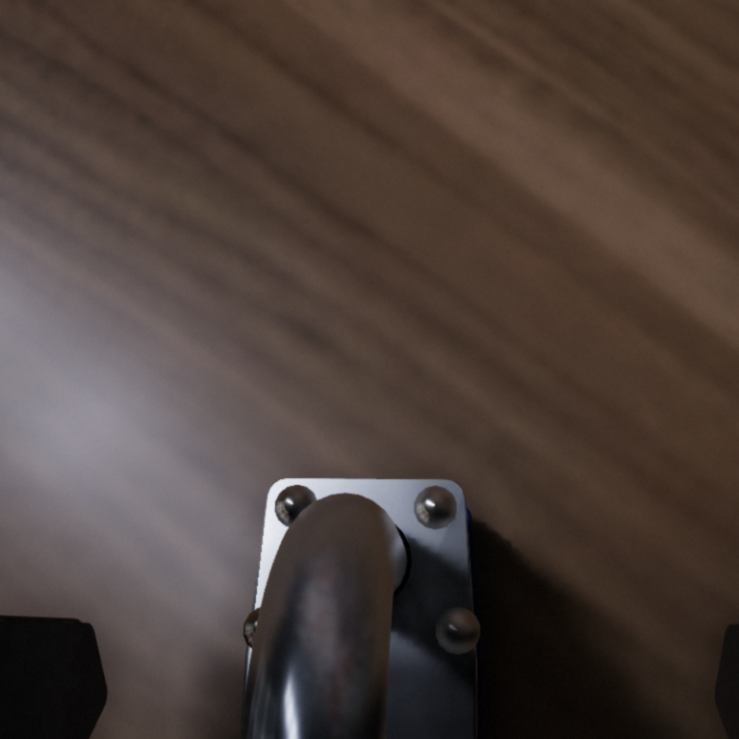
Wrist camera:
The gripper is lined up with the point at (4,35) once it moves 2.9 in to the left and 2.5 in up.
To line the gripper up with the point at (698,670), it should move 1.6 in to the right and 0.7 in down.
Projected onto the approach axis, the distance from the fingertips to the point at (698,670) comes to 0.7 in.
